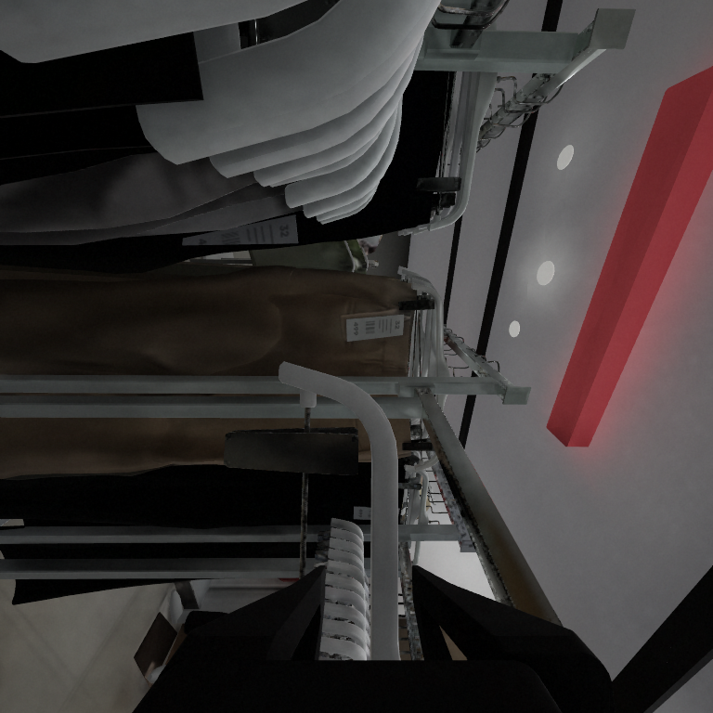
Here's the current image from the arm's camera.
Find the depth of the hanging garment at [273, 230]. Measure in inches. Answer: 9.5
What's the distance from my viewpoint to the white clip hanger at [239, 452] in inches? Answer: 4.9
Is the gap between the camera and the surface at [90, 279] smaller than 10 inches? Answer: no
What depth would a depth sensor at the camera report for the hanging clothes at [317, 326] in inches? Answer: 18.9
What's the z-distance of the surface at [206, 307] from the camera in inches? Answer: 18.4
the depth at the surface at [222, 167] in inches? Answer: 2.9
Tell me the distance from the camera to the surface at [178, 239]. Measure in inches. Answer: 16.1
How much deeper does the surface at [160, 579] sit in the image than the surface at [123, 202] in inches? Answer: 21.0
